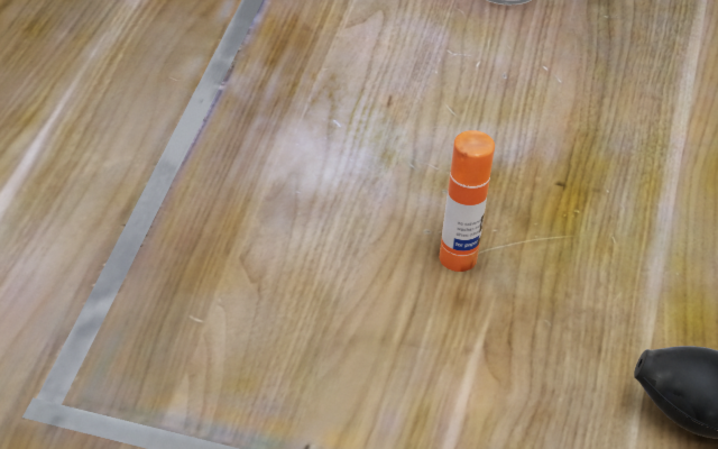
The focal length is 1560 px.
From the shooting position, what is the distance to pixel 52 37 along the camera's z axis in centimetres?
122.5

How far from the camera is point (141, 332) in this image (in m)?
1.00

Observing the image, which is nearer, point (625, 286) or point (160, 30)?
point (625, 286)

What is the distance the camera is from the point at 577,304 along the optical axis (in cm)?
104.3

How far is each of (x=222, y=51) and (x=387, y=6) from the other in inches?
5.89

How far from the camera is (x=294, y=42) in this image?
48.81 inches

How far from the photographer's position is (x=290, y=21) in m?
1.26

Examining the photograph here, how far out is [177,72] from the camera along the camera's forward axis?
120.2 centimetres

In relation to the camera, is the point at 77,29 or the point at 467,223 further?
the point at 77,29

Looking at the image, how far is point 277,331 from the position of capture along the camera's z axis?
1009mm

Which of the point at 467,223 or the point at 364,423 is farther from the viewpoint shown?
the point at 467,223

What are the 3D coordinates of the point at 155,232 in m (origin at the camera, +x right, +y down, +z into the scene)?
(-0.140, 0.006, 1.070)

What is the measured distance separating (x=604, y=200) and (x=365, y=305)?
20.8 centimetres

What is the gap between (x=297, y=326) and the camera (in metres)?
1.01

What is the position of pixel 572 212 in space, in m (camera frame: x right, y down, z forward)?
(0.152, -0.008, 1.111)

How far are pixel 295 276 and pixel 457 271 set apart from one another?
0.360 ft

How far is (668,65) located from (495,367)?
0.37m

